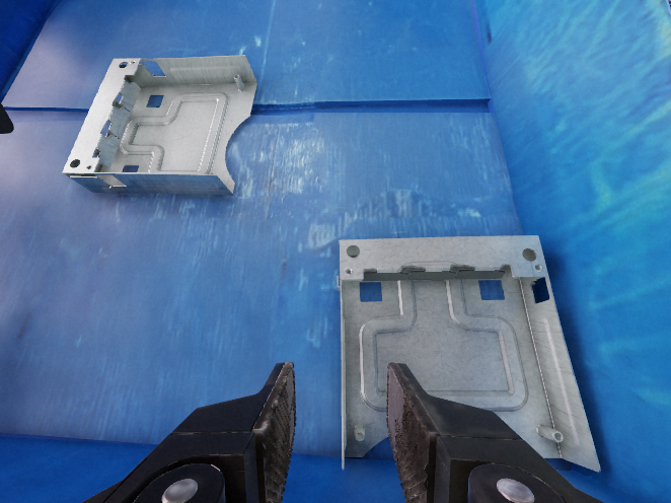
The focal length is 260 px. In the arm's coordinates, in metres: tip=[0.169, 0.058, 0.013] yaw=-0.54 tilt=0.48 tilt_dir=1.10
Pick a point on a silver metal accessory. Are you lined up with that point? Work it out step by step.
Silver metal accessory: at (195, 165)
Where the gripper would land: (342, 394)
Offset right in the image ≈ -0.113 m
Offset up in the image ≈ 0.163 m
Image right, in the arm's axes = (cos(yaw), sin(yaw)) = (cos(-0.54), sin(-0.54)) = (0.858, -0.514)
Image up, in the arm's axes = (-sin(yaw), cos(yaw)) = (0.514, 0.858)
Move = offset right × image right + offset up × image up = -0.113 × (0.858, -0.514) + 0.163 × (0.514, 0.858) = (-0.013, 0.198) m
New position = tip + move = (0.169, 0.058) + (-0.013, 0.198) = (0.156, 0.256) m
Length of the move = √((-0.013)² + 0.198²) = 0.198 m
Lined up (within 0.02 m)? 0.198 ≥ 0.02, so no
